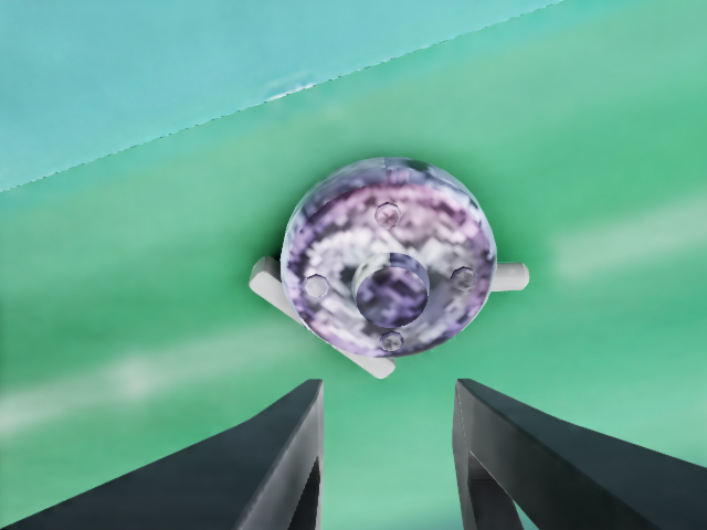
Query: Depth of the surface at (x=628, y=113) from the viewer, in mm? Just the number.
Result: 138
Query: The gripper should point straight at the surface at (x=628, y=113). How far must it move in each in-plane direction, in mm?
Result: 56 to the right / 49 up
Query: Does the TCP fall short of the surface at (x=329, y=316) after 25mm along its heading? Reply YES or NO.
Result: YES
